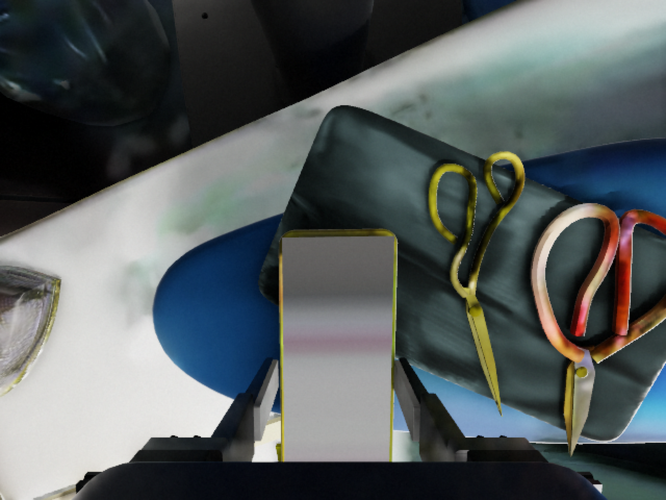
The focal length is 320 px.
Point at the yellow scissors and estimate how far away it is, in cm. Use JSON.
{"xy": [486, 360], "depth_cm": 22.6}
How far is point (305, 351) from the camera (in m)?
0.188
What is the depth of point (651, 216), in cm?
20.7
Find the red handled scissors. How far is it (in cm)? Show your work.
Location: (624, 336)
Edge pixels: (543, 330), (651, 330)
Apparent size = 651 - 543 = 108 px
Real size ≈ 7.0 cm
Distance = focal length × real size / apparent size = 320 × 7.0 / 108 = 20.7 cm
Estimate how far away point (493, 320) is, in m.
0.227
